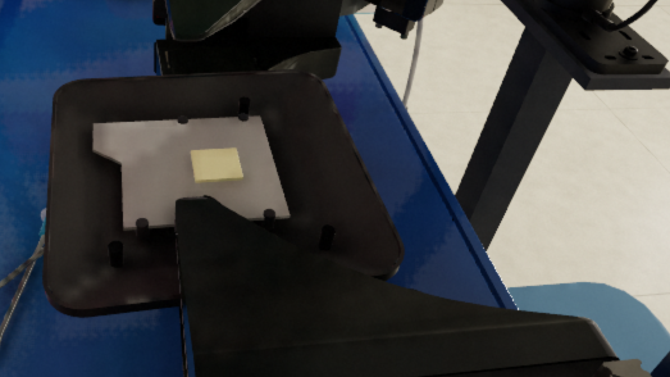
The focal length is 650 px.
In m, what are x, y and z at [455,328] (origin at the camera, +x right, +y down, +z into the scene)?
(0.028, 0.033, 0.163)

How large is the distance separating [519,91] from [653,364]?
312 millimetres

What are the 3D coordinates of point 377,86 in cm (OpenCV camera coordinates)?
(3.2, -8.1, 51.4)

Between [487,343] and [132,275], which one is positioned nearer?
[487,343]

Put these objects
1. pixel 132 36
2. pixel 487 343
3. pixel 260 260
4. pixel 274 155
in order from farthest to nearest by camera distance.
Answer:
pixel 132 36 > pixel 274 155 > pixel 260 260 > pixel 487 343

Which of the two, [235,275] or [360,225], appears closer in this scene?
[235,275]

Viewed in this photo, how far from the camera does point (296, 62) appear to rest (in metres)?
0.339

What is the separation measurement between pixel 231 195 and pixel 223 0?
89mm

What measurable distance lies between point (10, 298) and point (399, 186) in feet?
0.797

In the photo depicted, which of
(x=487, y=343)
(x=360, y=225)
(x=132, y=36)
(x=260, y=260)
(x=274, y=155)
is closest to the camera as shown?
(x=487, y=343)

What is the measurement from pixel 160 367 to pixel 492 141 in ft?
1.652

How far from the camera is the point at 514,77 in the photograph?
2.219ft

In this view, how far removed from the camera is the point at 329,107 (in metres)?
0.263

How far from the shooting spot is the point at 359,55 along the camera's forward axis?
1.781 ft

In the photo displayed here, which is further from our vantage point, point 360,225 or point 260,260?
point 360,225

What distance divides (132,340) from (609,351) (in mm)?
224

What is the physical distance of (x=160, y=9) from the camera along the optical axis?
316 millimetres

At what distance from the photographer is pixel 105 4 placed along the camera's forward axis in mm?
534

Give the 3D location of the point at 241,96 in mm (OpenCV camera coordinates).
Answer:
(-39, -38, 264)

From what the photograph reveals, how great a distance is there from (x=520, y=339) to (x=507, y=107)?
55.8cm

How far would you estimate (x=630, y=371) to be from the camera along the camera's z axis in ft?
0.490

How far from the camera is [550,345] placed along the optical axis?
0.164m

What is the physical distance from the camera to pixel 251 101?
26.5 centimetres
